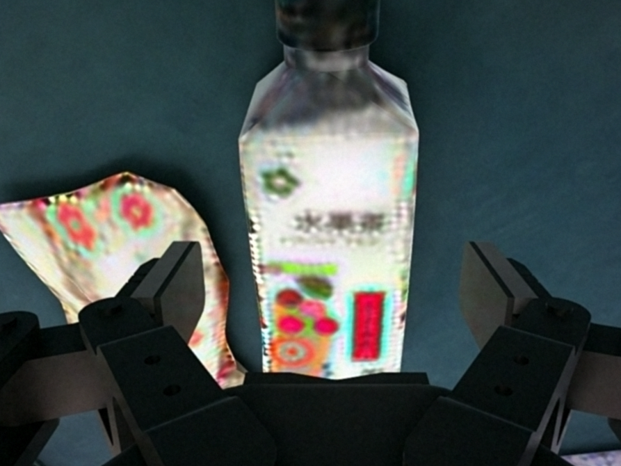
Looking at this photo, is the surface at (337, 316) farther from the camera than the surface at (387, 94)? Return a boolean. true
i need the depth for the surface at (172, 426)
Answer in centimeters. 6.4
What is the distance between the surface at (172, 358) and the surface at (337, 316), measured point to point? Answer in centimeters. 12.6
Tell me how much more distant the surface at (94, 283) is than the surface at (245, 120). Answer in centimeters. 5.0
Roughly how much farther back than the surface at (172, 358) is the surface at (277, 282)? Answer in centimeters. 11.1
